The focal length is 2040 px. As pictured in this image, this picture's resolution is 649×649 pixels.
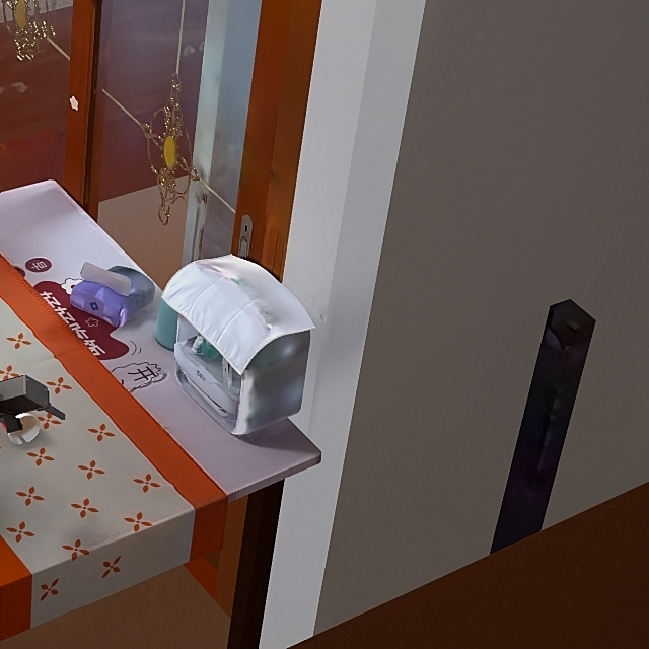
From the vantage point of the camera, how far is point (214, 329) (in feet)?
14.24

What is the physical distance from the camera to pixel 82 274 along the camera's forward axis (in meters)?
4.70

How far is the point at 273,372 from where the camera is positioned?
14.293 ft

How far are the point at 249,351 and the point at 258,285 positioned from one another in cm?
17.1

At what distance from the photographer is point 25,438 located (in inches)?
171.62

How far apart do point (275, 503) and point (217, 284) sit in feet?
1.75

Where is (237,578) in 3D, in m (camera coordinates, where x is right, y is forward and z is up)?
(-0.201, 4.728, -0.589)

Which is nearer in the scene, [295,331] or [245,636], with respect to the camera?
[295,331]

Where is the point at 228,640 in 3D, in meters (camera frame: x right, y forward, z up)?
(-0.228, 4.856, -0.752)

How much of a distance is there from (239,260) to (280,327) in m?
0.26

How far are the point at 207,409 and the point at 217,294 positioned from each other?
0.923ft

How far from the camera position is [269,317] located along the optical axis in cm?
429.7

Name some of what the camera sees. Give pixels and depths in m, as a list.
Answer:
- purple tissue pack [129,292]: 4.668 m
- white storage cabinet [262,336]: 4.277 m

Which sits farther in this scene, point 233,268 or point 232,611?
point 232,611

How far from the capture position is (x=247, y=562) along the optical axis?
466.5 centimetres

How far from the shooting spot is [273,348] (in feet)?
14.15

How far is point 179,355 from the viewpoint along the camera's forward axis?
448.7 centimetres
